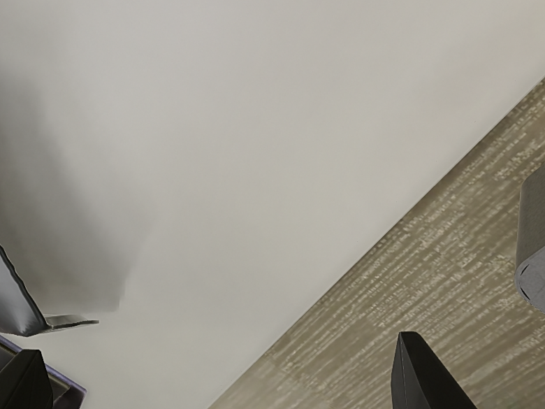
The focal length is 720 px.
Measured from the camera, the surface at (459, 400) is 10 centimeters away.
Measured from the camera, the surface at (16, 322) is 29 centimeters away.
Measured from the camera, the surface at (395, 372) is 13 centimeters away.
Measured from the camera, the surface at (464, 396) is 10 centimeters away.
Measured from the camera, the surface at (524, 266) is 90 centimeters away.
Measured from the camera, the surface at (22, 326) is 29 centimeters away.
